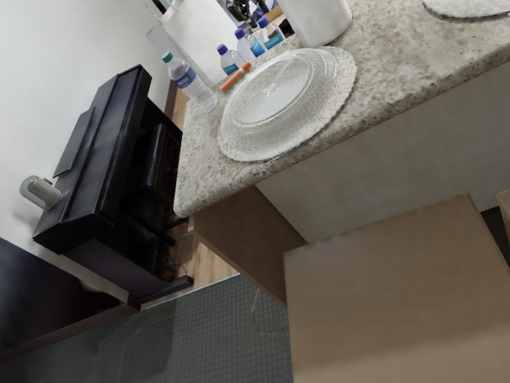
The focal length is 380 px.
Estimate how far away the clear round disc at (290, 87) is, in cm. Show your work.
Real span ≈ 32.7 cm
Opposite edges: (223, 138), (333, 56)
Span in pixels = sqrt((333 - 223)^2 + (138 - 56)^2) = 137 px
Depth = focal length * real span / span in pixels = 380 * 32.7 / 137 = 90.7 cm
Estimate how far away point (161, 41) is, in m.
1.242
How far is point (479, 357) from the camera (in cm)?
67.8
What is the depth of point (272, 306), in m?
1.791
